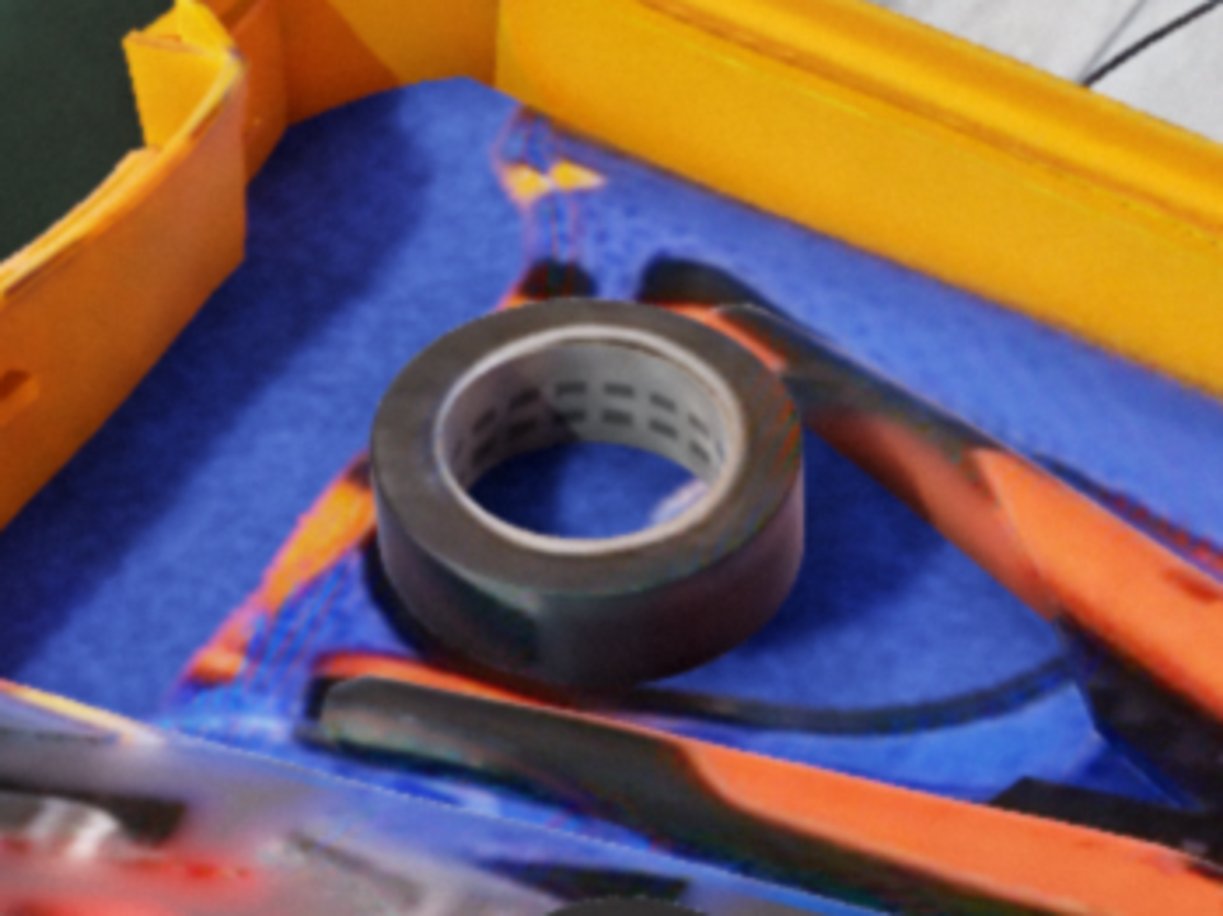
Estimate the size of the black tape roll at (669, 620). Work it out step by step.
True size ≈ 5.4 cm
Edge pixels: (373, 491), (803, 491)
Size in pixels = 803 - 373 = 430 px
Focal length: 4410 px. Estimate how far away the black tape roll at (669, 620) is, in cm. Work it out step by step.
Depth = focal length * true size / size in pixels = 4410 * 5.4 / 430 = 55.4 cm
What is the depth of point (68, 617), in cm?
55.6
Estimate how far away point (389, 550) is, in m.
0.557
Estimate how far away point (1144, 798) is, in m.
0.546
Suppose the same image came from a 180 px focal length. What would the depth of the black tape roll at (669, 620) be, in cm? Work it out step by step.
Depth = focal length * true size / size in pixels = 180 * 5.4 / 430 = 2.3 cm
